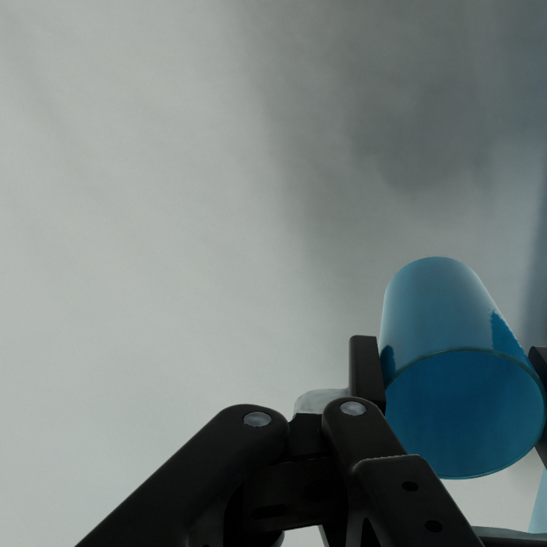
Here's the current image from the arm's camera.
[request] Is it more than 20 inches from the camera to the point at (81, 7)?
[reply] No.
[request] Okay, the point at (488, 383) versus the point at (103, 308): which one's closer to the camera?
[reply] The point at (488, 383).
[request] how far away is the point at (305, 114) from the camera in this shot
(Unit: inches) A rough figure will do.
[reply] 10 inches.
